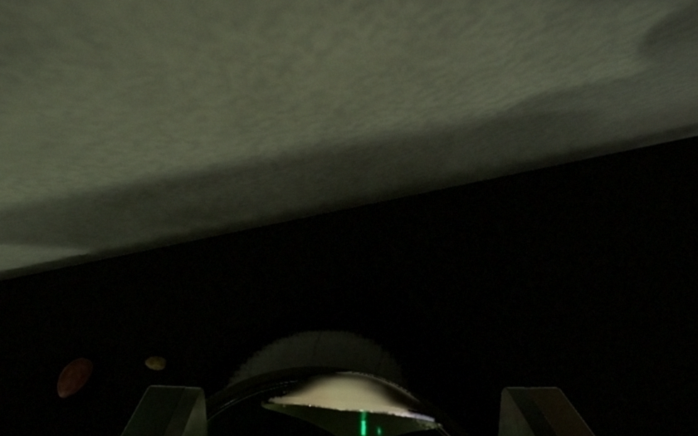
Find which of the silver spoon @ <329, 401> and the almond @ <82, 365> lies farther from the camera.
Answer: the almond
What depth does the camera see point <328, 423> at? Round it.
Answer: around 5 in
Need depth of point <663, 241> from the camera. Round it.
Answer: around 9 in
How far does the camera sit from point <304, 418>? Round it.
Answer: around 5 in
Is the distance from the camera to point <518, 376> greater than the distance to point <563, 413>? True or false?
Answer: true
